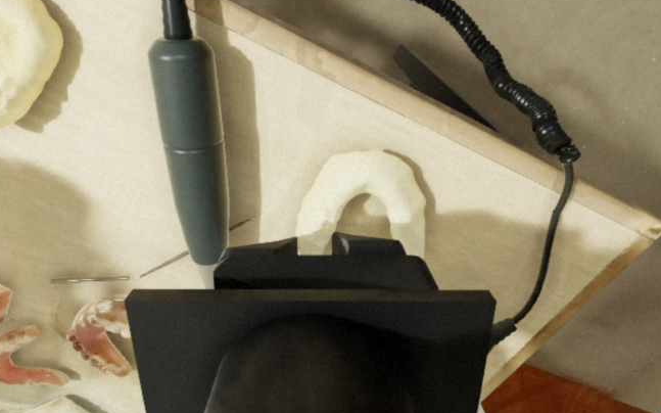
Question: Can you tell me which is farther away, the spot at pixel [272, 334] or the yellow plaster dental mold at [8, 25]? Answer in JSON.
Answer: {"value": "yellow plaster dental mold at [8, 25]"}

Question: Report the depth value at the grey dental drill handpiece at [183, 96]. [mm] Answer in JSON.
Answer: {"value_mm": 162}

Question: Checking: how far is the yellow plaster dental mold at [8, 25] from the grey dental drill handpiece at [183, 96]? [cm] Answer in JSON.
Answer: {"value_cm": 7.7}

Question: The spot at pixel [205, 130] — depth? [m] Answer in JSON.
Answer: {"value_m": 0.172}

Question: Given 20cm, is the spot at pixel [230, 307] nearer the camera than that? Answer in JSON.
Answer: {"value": true}

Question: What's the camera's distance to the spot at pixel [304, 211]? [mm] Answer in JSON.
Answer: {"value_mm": 209}

